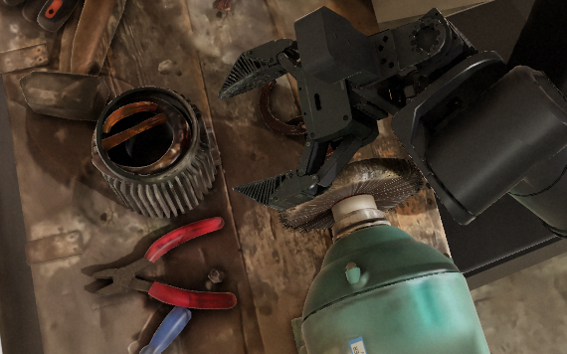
Compute the depth of the hammer @ (74,100) in camera coordinates. Write numbers in words. One thousand one hundred twenty-seven millimetres.
Compute the depth of the red handled pliers @ (195,300) in camera coordinates. Write numbers in words. One thousand forty millimetres.
Compute the depth of the grey finned motor stator @ (162,182) in camera coordinates. Write numbers in words. One thousand fourteen millimetres.
